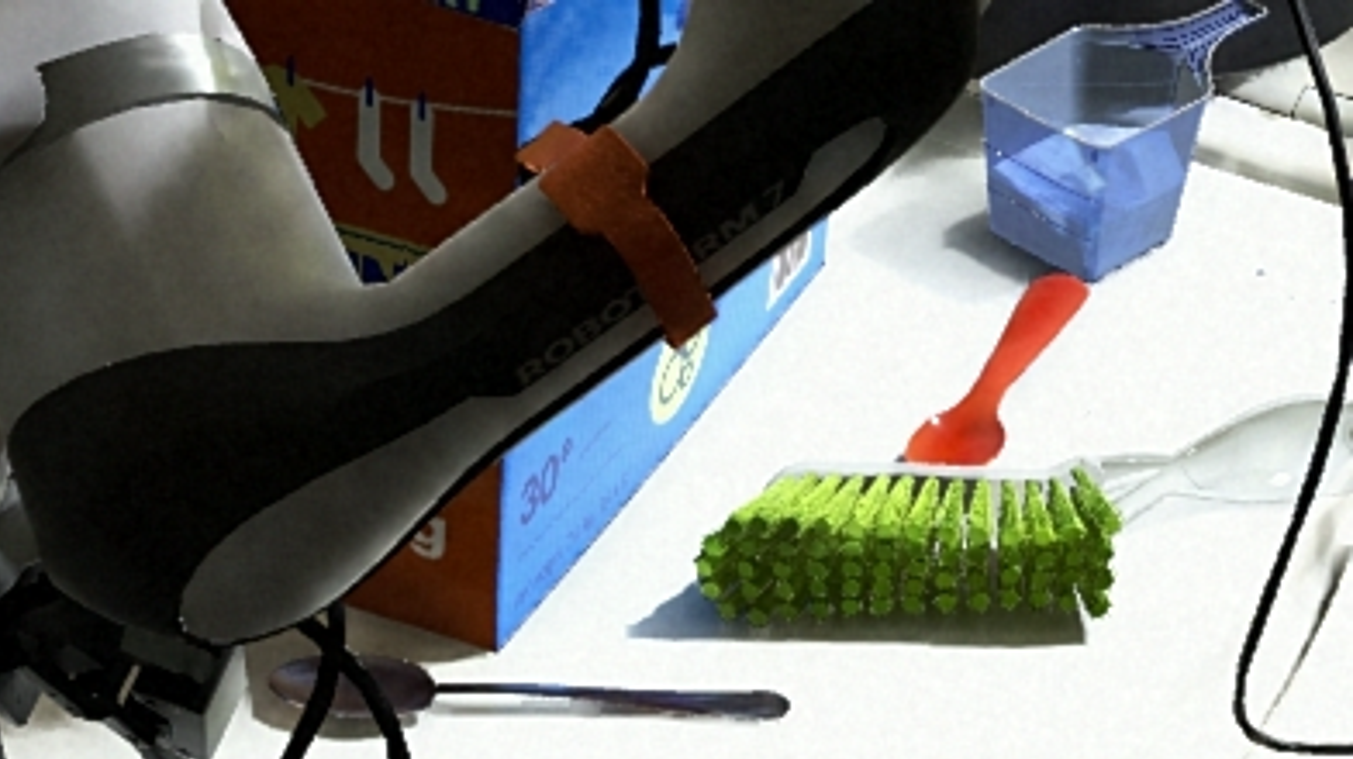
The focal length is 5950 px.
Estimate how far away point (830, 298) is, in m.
2.217
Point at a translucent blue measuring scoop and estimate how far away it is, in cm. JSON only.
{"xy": [1133, 136], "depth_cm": 218.8}
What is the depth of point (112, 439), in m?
1.414
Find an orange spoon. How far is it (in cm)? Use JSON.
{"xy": [947, 436], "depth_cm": 214.0}
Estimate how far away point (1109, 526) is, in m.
2.026
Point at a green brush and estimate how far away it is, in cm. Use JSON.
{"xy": [1264, 453], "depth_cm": 213.1}
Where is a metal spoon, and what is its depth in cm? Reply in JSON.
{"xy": [398, 674], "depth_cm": 201.1}
